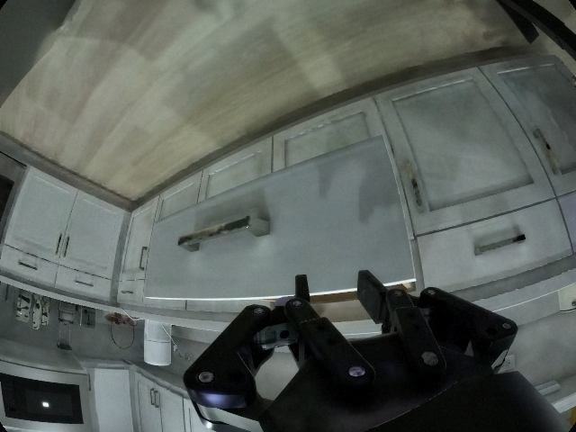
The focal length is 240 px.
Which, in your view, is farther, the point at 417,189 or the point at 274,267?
the point at 417,189

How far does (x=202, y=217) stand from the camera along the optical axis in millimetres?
370

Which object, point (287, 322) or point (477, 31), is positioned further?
point (477, 31)

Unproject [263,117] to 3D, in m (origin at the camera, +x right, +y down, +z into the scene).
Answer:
(-0.120, -0.479, 1.117)

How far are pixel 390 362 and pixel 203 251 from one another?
0.312 m

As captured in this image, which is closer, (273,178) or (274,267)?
(274,267)

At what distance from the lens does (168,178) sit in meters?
1.564

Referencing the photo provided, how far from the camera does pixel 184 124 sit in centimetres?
111.9

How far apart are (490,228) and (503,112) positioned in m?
0.408

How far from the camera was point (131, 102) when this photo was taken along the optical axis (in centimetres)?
92.7

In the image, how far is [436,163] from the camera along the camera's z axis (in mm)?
624

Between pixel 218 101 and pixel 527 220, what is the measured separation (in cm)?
123.6

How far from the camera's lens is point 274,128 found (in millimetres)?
1189

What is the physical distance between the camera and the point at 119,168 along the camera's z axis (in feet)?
4.597

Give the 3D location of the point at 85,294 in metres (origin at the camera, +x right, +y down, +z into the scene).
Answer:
(-1.416, 0.552, 1.235)

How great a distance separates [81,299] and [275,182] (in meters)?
1.801

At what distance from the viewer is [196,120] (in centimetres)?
110.0
